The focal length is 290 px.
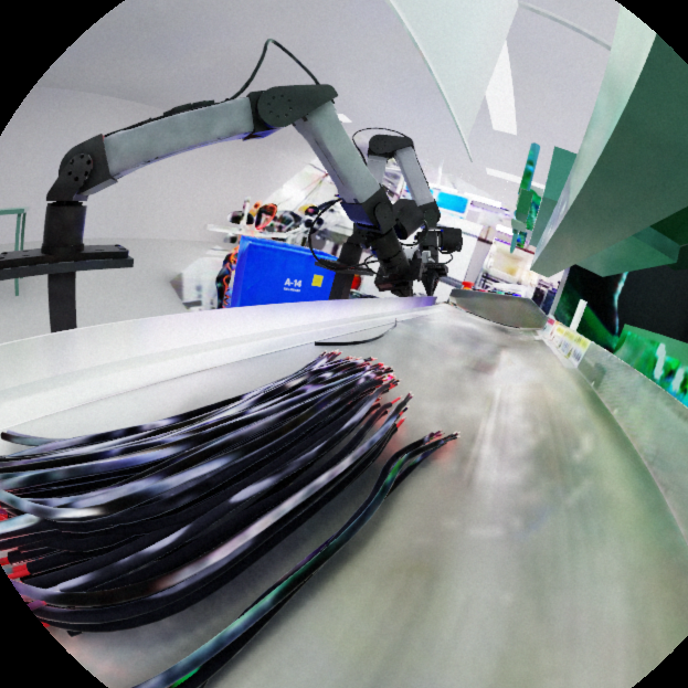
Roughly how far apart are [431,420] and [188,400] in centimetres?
14.1

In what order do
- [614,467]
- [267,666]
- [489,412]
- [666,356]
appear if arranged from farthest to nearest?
1. [666,356]
2. [489,412]
3. [614,467]
4. [267,666]

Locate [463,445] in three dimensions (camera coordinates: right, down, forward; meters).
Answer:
(0.067, 0.058, 0.150)

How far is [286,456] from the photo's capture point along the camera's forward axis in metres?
0.09

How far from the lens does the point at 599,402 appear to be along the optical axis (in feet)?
0.59

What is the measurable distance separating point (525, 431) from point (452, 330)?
1.062 ft

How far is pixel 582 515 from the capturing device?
0.08 m

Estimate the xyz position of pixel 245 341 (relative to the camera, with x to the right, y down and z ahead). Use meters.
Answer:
(-0.075, -0.002, 0.217)

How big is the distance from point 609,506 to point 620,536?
0.067 ft

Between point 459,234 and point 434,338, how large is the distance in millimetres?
542

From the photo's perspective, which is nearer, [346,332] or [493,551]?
[493,551]

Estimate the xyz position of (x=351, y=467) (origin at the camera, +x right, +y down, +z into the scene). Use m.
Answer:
(0.002, 0.043, 0.097)

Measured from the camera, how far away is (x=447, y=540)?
8.5cm

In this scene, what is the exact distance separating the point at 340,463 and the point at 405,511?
37mm

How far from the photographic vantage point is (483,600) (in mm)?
57

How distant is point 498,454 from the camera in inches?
5.50

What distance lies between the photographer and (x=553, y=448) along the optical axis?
134 millimetres

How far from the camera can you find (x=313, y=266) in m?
1.46

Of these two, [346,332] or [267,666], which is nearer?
[267,666]

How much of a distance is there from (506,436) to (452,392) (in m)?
0.07

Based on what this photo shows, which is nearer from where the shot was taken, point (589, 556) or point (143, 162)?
point (589, 556)

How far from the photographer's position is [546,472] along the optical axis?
0.12 m

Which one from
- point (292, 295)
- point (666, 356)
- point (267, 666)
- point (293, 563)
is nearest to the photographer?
point (267, 666)
